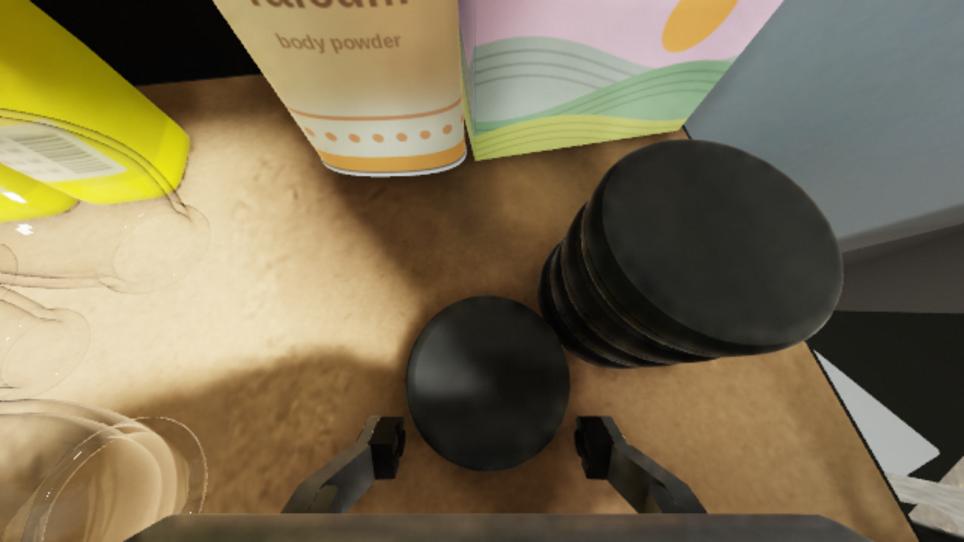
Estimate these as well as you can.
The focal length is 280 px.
- What's the spacing between the jaw tips and the clear cup near 98,193? Tell me briefly.
- Looks like 193 mm.
- What's the spacing between the jaw tips and the spot at pixel 547,115? Tell me briefly.
- Looks like 179 mm.
- What's the spacing between the jaw tips and the spot at pixel 380,133? Tell me briefly.
- Looks like 166 mm.
- What's the spacing between the jaw tips and the spot at pixel 428,44? Tell me briefly.
- Looks like 174 mm.
